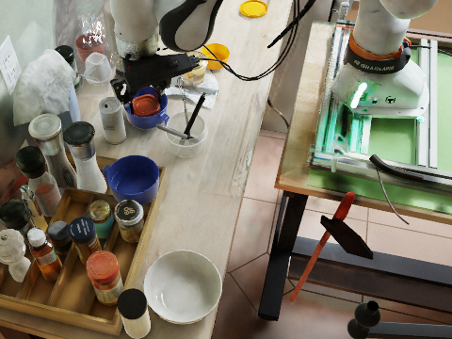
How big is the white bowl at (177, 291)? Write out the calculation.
Actual size ≈ 13.9 cm
Opposite edges: (155, 313), (209, 259)
Size in the image = √((209 - 155)² + (313 - 259)²) = 76 px
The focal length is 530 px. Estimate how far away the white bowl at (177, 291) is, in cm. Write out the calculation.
Distance from the camera = focal length × actual size / size in the image = 530 × 13.9 / 76 = 96.9 cm
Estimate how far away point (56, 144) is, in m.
1.038
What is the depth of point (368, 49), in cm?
116.3
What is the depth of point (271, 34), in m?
1.458
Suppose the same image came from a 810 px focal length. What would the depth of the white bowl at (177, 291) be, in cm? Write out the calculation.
Distance from the camera = focal length × actual size / size in the image = 810 × 13.9 / 76 = 148.1 cm
